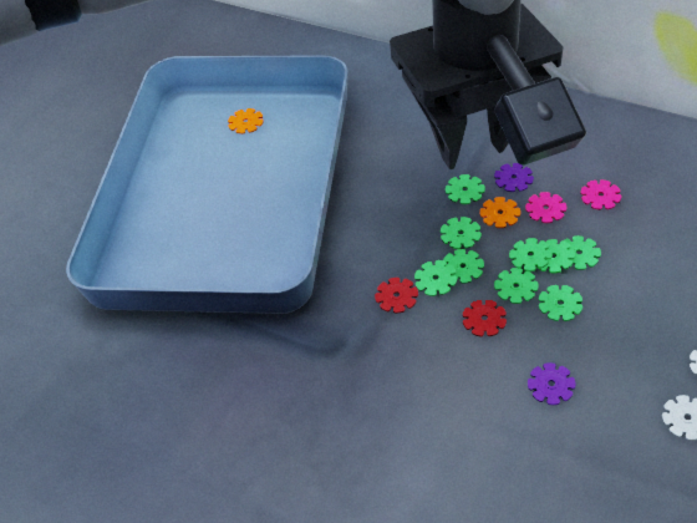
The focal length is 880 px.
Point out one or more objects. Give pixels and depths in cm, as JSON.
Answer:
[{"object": "purple snowflake block", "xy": [538, 374], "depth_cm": 59.6}, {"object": "blue container", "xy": [162, 214], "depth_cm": 73.5}]

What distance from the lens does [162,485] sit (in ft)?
1.911

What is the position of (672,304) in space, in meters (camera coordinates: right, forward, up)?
(0.235, 0.621, -0.031)

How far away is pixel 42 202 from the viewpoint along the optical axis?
76.4cm

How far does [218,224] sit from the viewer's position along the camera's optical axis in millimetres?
720

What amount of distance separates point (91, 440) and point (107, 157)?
282 mm

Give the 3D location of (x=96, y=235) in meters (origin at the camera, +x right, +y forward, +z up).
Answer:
(-0.195, 0.699, 0.020)

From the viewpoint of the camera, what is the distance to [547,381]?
23.28 inches

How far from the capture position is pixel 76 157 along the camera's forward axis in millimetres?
796

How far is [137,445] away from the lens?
0.604 metres

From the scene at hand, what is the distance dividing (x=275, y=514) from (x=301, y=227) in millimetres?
239

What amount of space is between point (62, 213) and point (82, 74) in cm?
18.7

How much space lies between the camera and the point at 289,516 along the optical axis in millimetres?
558

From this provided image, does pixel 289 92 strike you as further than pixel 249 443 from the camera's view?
Yes

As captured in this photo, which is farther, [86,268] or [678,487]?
[86,268]

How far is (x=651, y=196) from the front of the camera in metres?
0.688

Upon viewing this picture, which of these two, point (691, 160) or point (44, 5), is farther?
point (691, 160)

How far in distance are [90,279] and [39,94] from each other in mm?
264
